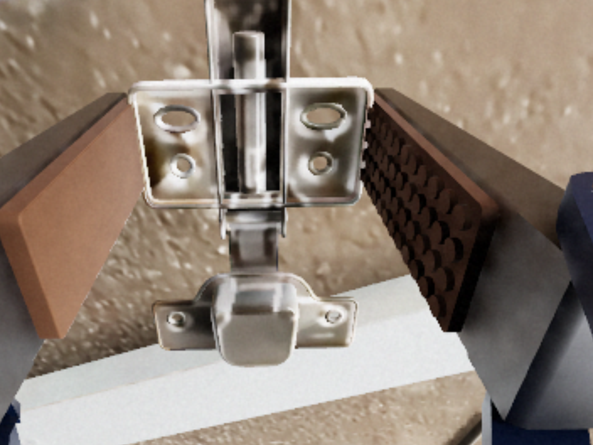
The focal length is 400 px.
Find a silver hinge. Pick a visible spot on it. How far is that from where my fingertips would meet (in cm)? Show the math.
Where the fingertips would meet: pixel (251, 131), depth ~ 9.9 cm
Silver hinge: pixel (238, 110), depth ~ 9.0 cm
Forward = object depth - fingertip depth = 9.0 - 9.9 = -0.9 cm
Right of the fingertips ~ -0.3 cm
Down from the fingertips ~ -0.4 cm
Distance = sqrt(forward**2 + right**2 + down**2) = sqrt((-0.9)**2 + (-0.3)**2 + (-0.4)**2) = 1.0 cm
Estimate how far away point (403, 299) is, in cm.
16.8
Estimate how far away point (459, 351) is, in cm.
17.2
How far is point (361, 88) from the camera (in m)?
0.086
